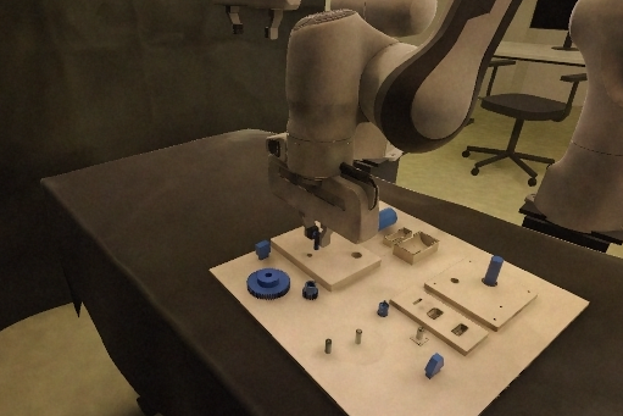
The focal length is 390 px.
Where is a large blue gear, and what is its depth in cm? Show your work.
Pixel: (267, 289)
Endpoints: (246, 284), (289, 284)
Size in the image = 289 - 246 = 43 px
Physical size ≈ 6.2 cm
Distance = focal length · physical size / size in the image = 390 · 6.2 / 43 = 56.2 cm
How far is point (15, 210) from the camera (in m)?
1.384
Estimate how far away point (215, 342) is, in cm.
47.7
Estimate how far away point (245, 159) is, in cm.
100.2
